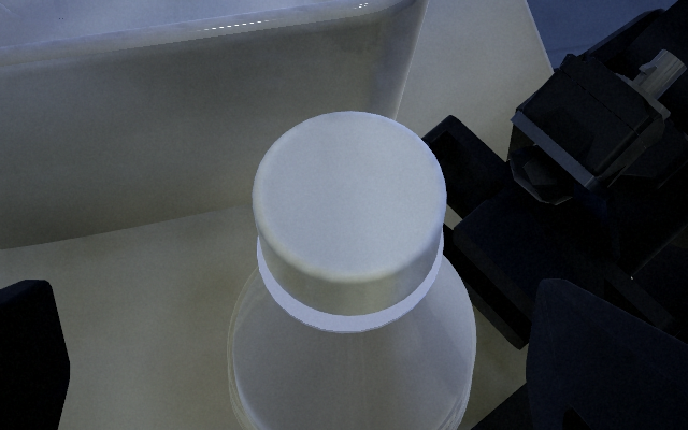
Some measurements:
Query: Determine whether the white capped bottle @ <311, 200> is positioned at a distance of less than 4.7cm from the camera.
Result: no
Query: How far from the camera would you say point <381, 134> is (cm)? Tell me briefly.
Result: About 11.9cm from the camera.
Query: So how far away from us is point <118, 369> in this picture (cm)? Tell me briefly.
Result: 33.4cm from the camera.
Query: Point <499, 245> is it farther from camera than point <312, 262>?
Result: yes
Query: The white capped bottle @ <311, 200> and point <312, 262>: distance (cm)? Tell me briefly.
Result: Around 1.0cm.
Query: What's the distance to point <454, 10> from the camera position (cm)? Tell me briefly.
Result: 42.4cm from the camera.
